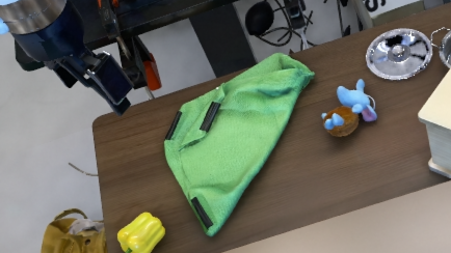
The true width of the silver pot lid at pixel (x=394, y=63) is 0.10 m.
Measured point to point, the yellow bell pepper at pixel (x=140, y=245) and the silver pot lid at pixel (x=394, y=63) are 0.45 m apart.
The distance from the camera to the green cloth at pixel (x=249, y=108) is 1.35 m.
